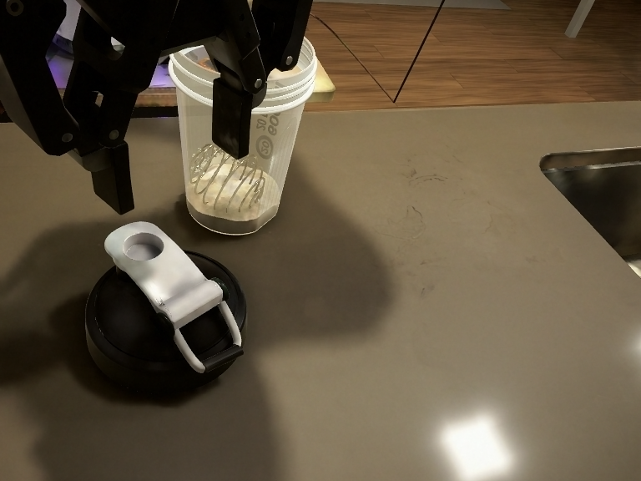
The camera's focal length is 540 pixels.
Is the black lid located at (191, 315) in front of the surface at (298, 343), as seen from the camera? yes
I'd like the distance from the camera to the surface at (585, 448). The camera is 0.325 meters from the surface at (585, 448).
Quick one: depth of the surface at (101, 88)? The surface at (101, 88) sits about 0.210 meters away.
